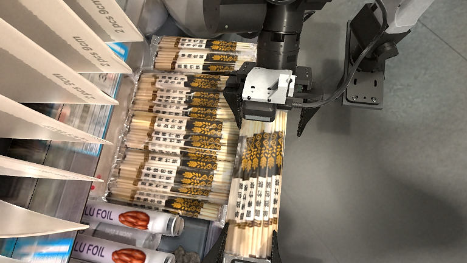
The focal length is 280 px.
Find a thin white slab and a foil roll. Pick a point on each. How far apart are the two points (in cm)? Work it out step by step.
Thin white slab: pixel (23, 166), depth ~ 11.5 cm
Foil roll: pixel (159, 224), depth ~ 46.7 cm
Offset across the image ~ 14.6 cm
Depth offset = 46.7 - 11.5 = 35.2 cm
Total distance = sqrt(offset across the image**2 + depth offset**2) = sqrt(14.6**2 + 35.2**2) = 38.1 cm
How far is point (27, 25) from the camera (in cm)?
13.7
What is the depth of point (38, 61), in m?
0.122
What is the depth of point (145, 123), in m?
0.538
